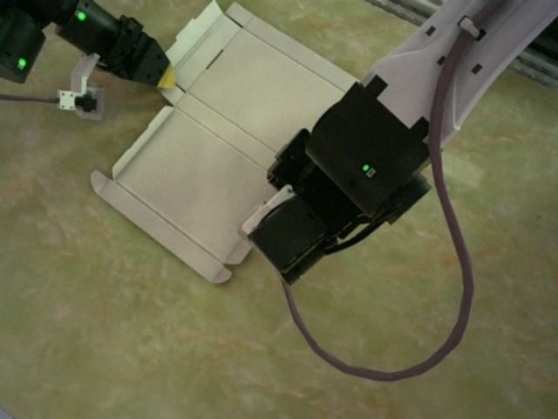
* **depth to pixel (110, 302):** 50.2 centimetres.
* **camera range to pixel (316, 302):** 49.4 centimetres.
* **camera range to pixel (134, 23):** 48.1 centimetres.
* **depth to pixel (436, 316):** 48.6 centimetres.
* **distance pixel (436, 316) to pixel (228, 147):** 33.8 centimetres.
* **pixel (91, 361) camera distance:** 48.5 centimetres.
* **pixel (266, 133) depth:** 55.0 centimetres.
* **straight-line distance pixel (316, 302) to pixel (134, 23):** 39.8 centimetres.
